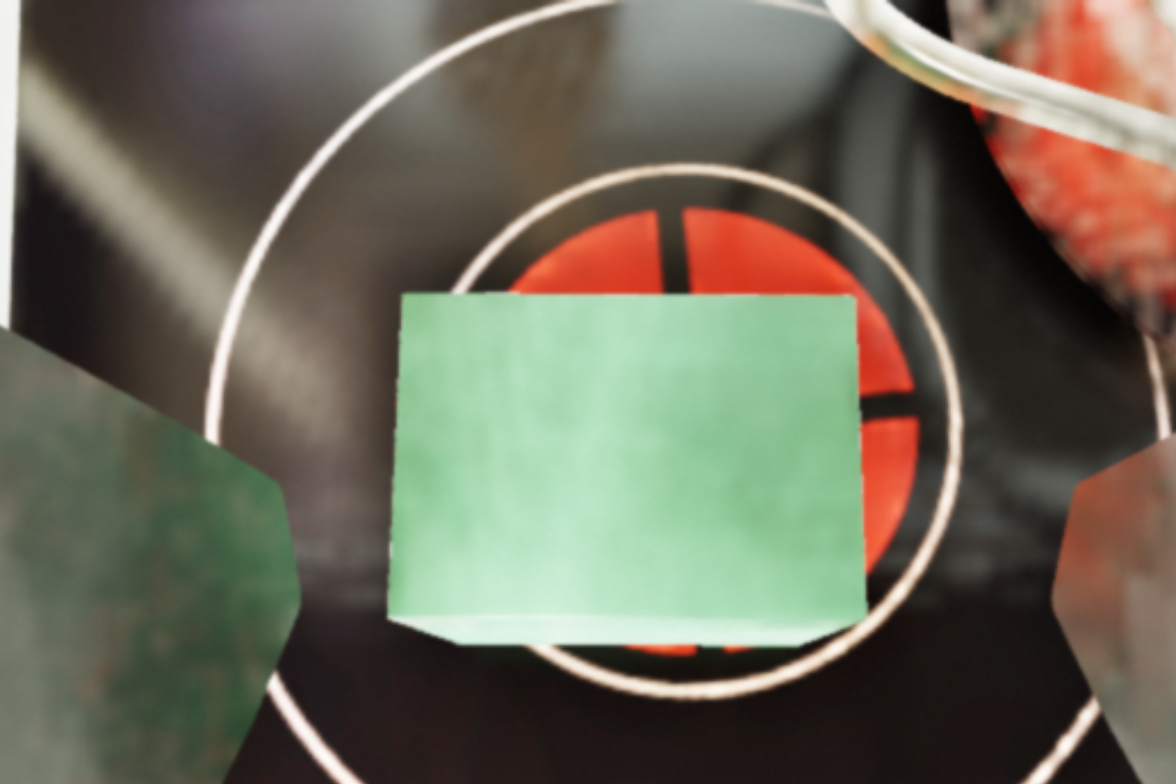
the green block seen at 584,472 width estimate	3.7 centimetres.
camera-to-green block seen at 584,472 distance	9.4 centimetres.
